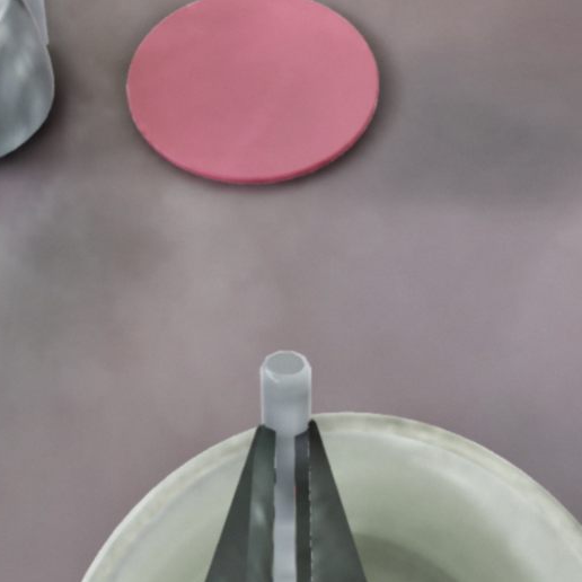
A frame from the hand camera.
Can you tell how far pixel (363, 397) is from the camera (centimeters)? Approximately 25.0 cm.
Which is more close to camera, pixel (393, 450) or the red round coaster located at (196, 99)? Pixel (393, 450) sits closer.
Quick one: depth of pixel (329, 137) (centimeters)? Looks like 29.2 cm.
From pixel (363, 397), how far is the red round coaster located at (196, 99) (centimeters)? Approximately 12.4 cm.
Report the point-to-point distance between pixel (156, 394) and pixel (393, 450). Answer in centimeters. I get 11.2 cm.
Guess how far pixel (320, 228) is from the lens. Answer in centimeters. Looks like 27.9 cm.
Estimate the true distance between pixel (320, 228) and pixel (329, 137). Answer in centimeters. Somewhere around 3.5 cm.
Tell me the distance between the camera and pixel (545, 403). Answer in centimeters. Maybe 24.9 cm.
